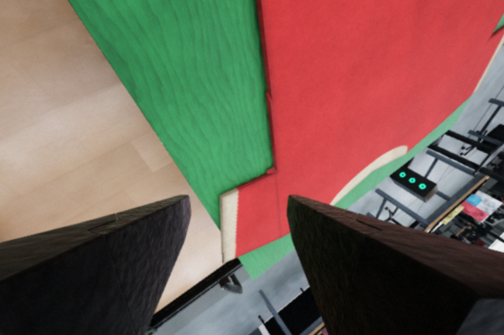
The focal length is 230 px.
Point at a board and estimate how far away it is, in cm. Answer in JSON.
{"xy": [209, 122], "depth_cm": 13.4}
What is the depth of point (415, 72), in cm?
21.9
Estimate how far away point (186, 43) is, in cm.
10.4
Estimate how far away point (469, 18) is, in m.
0.21
